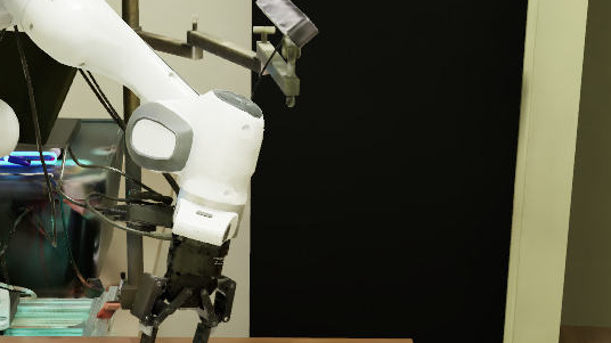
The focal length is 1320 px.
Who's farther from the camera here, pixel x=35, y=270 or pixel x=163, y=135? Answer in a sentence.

Of the pair pixel x=35, y=270 and pixel x=163, y=135, the one farther out is pixel x=35, y=270.

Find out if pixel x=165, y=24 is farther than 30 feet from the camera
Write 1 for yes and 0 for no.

0

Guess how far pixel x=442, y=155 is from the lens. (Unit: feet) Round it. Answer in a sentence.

Pixel x=442, y=155 appears at a camera distance of 11 feet.

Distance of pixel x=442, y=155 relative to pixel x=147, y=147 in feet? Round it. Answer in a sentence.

As the crow flies, pixel x=147, y=147 to pixel x=442, y=155 is 6 feet.

